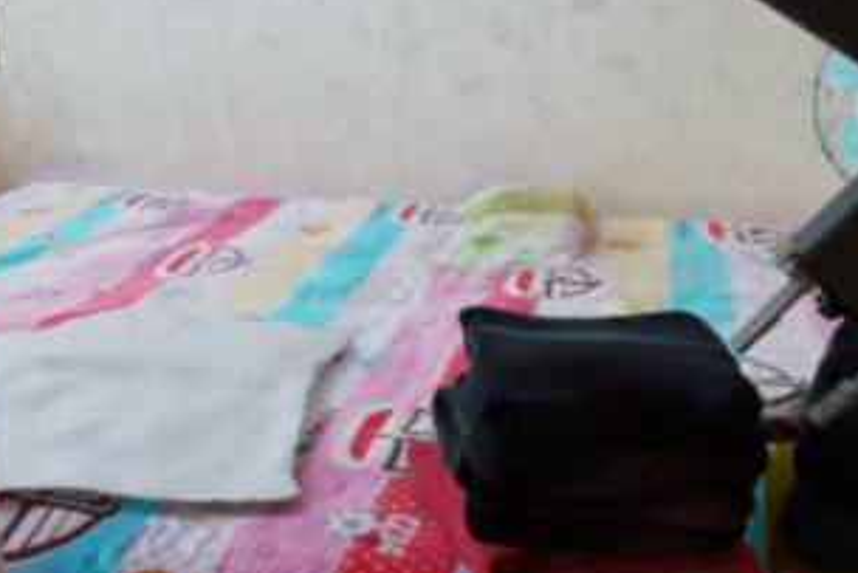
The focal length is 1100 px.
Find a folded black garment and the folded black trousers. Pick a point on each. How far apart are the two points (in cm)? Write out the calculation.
Folded black garment: pixel (692, 376), depth ≈ 82.2 cm
Folded black trousers: pixel (633, 512), depth ≈ 83.9 cm
Difference across the image ≈ 11.2 cm
Depth difference = 83.9 - 82.2 = 1.7 cm
Straight-line distance = sqrt(difference across the image^2 + depth difference^2) = sqrt(11.2^2 + 1.7^2) = 11.3 cm
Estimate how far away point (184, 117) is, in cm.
243.9
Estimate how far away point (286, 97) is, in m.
2.36
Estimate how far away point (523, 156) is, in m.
2.26
